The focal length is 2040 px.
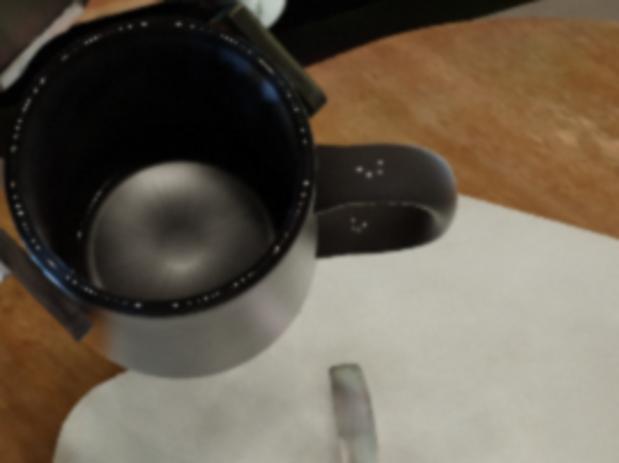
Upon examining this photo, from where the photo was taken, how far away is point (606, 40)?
90.2cm

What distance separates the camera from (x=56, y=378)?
2.364 ft

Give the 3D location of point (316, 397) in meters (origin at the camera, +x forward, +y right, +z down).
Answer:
(0.708, 0.002, 0.057)

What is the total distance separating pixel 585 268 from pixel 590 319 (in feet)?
0.099

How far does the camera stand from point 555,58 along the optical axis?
890 mm

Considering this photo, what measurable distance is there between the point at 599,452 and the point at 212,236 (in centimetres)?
15.8

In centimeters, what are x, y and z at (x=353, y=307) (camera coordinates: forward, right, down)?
(74.9, 1.6, 2.8)

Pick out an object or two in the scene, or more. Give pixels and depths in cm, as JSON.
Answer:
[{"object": "black mug", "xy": [157, 153], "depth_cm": 62.8}]

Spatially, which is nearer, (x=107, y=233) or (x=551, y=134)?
(x=107, y=233)

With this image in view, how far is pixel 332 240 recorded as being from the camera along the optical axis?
60.3cm

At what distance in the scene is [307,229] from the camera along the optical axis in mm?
544

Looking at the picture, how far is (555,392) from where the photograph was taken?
0.709m

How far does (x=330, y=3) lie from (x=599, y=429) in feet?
1.029

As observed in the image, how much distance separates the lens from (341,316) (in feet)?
2.443

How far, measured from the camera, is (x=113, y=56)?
0.551 meters

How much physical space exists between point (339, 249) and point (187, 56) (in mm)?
83
